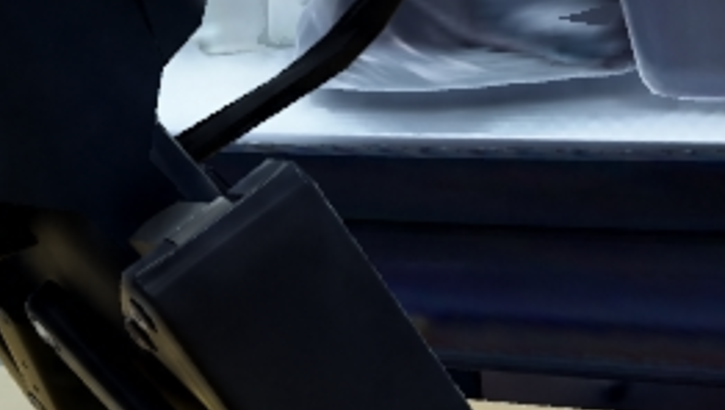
the spot at pixel 31,355 distance from lens (cm): 42.5
the spot at pixel 231,308 depth (cm): 34.5
measured distance the spot at pixel 474,9 to the spot at pixel 441,4 (cm): 1.4
camera range to the spot at pixel 574,245 (cm): 104.8
measured depth of the spot at pixel 449,150 (cm): 104.9
camera range to the spot at pixel 441,4 (cm): 107.0
